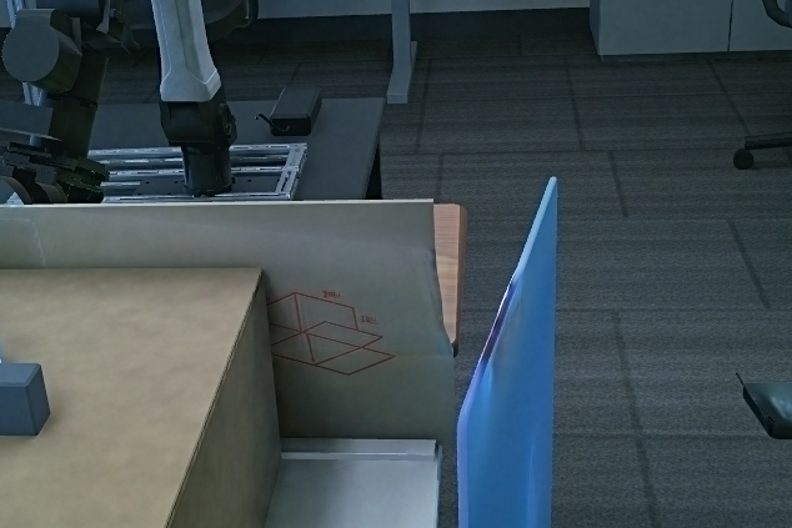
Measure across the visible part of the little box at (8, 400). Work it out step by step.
Actual size: about 5.0 cm
Edges: (8, 363), (8, 435)
Size in the image = 435 - 363 = 72 px
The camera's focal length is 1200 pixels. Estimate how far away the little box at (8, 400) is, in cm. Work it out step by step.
Depth = focal length * actual size / size in the image = 1200 * 5.0 / 72 = 83.3 cm
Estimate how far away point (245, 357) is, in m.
0.978
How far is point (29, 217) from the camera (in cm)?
105.2
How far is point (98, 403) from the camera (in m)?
0.870
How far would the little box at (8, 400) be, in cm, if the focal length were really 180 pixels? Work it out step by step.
Depth = focal length * actual size / size in the image = 180 * 5.0 / 72 = 12.5 cm
